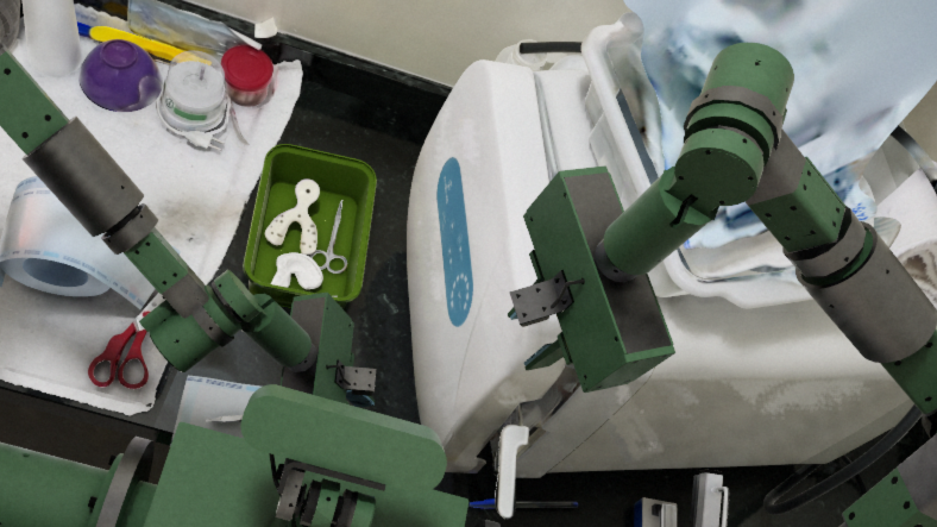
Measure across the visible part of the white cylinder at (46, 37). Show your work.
True span ≈ 6.8 cm
Opposite edges: (26, 40), (78, 34)
Span in pixels = √((78 - 26)² + (40 - 34)²) = 52 px
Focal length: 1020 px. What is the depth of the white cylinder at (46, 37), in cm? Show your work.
Depth = focal length × true span / span in pixels = 1020 × 6.8 / 52 = 133.4 cm
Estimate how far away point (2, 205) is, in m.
1.33
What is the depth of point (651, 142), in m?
1.02
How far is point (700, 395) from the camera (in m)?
1.08
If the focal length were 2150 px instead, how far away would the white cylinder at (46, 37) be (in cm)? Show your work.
Depth = focal length × true span / span in pixels = 2150 × 6.8 / 52 = 281.2 cm
